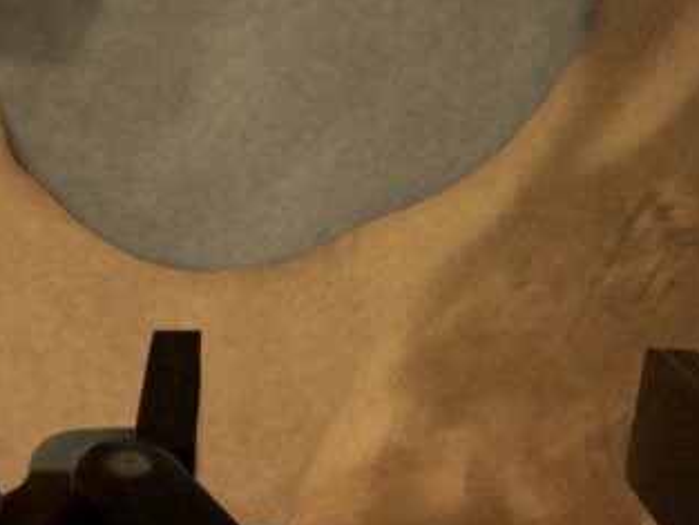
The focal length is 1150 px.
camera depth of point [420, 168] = 319 millimetres.
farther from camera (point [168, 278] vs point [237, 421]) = Point [237, 421].
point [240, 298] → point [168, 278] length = 29 millimetres.
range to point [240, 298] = 331 millimetres.
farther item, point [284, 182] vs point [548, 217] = Point [548, 217].
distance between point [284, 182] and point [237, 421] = 104 millimetres.
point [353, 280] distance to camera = 347 millimetres.
